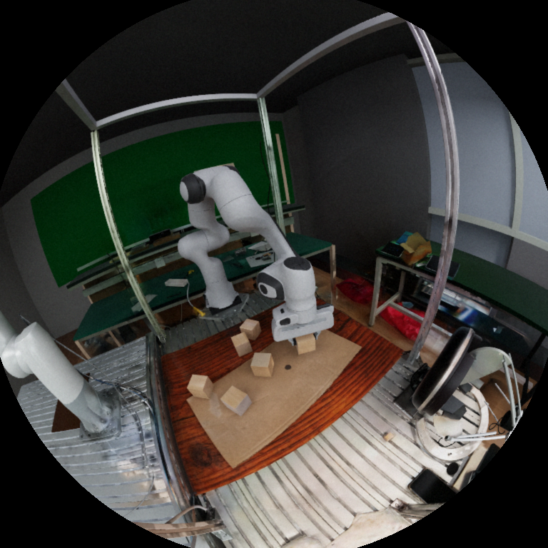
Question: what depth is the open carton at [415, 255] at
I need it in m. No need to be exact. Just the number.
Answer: 1.06

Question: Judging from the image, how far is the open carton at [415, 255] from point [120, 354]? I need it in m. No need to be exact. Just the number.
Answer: 1.74

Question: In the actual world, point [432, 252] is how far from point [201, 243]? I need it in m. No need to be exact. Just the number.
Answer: 1.60

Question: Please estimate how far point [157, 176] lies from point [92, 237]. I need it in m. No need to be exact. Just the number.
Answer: 0.82

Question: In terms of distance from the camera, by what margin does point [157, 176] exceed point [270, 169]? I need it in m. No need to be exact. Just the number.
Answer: 0.48

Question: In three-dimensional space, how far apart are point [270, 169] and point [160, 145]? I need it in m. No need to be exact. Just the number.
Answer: 1.20

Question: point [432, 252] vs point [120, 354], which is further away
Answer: point [432, 252]

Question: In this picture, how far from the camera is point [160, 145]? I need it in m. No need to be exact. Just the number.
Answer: 1.26

